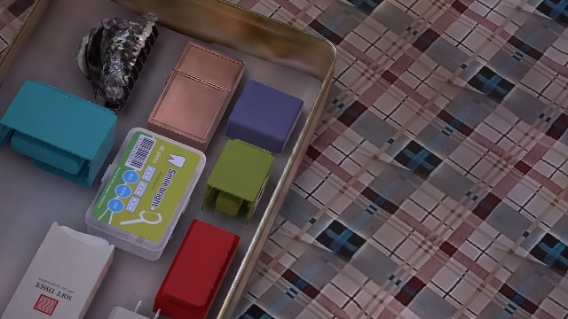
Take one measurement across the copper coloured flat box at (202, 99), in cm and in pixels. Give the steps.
Real size ≈ 4.4 cm
Endpoints: (166, 81), (225, 110)
Apparent size = √((225 - 166)² + (110 - 81)²) = 66 px
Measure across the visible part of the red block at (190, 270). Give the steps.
Real size ≈ 3.3 cm
Endpoints: (172, 262), (220, 285)
Apparent size = √((220 - 172)² + (285 - 262)²) = 53 px
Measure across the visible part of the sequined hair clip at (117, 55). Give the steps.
Real size ≈ 4.6 cm
Endpoints: (82, 38), (142, 67)
Apparent size = √((142 - 82)² + (67 - 38)²) = 67 px
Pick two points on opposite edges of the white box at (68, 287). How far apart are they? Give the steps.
Real size ≈ 4.3 cm
Endpoints: (29, 266), (92, 300)
Apparent size = √((92 - 29)² + (300 - 266)²) = 72 px
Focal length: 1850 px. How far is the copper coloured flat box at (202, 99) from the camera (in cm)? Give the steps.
Depth = focal length × real size / apparent size = 1850 × 4.4 / 66 = 123.3 cm
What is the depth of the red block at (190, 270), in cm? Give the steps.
Depth = focal length × real size / apparent size = 1850 × 3.3 / 53 = 115.2 cm
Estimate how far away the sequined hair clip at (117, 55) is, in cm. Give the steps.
Depth = focal length × real size / apparent size = 1850 × 4.6 / 67 = 127.0 cm
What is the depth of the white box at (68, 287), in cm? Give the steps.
Depth = focal length × real size / apparent size = 1850 × 4.3 / 72 = 110.5 cm
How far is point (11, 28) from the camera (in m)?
1.261
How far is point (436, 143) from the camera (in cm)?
125.1
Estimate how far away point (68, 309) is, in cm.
110.4
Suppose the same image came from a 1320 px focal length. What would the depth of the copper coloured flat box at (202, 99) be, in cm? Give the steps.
Depth = focal length × real size / apparent size = 1320 × 4.4 / 66 = 88.0 cm
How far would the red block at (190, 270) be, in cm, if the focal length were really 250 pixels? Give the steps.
Depth = focal length × real size / apparent size = 250 × 3.3 / 53 = 15.6 cm
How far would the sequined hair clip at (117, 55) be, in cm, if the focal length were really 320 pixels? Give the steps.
Depth = focal length × real size / apparent size = 320 × 4.6 / 67 = 22.0 cm
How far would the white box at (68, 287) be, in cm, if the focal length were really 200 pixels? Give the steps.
Depth = focal length × real size / apparent size = 200 × 4.3 / 72 = 11.9 cm
